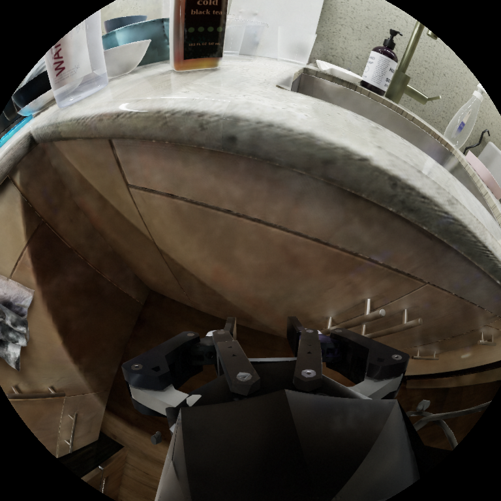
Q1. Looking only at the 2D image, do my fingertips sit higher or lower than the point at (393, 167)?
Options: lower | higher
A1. lower

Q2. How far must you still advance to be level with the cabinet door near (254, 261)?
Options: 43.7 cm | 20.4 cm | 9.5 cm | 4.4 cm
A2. 9.5 cm

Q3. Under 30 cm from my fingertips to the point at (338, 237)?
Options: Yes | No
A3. Yes

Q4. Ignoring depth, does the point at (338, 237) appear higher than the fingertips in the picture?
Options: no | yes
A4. yes

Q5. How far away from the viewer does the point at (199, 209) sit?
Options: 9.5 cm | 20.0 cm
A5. 20.0 cm

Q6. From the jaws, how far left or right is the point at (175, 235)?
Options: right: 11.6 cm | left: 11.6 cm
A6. left: 11.6 cm

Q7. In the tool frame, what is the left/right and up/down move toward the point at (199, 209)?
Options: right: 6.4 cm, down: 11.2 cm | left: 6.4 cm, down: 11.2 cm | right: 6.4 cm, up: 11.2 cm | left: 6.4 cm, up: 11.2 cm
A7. left: 6.4 cm, up: 11.2 cm

